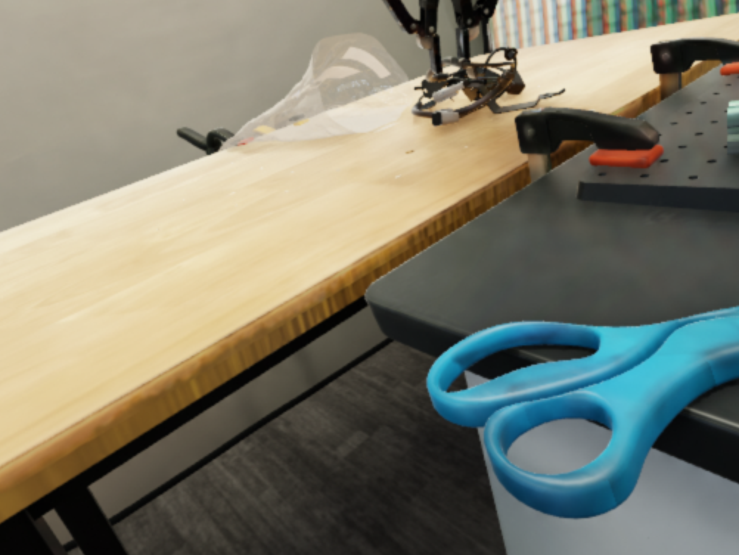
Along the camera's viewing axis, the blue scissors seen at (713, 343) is 0.18 m out.
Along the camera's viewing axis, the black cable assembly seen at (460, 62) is 0.51 m out.
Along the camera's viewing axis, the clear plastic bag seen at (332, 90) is 0.84 m out.
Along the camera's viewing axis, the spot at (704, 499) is 0.21 m out.
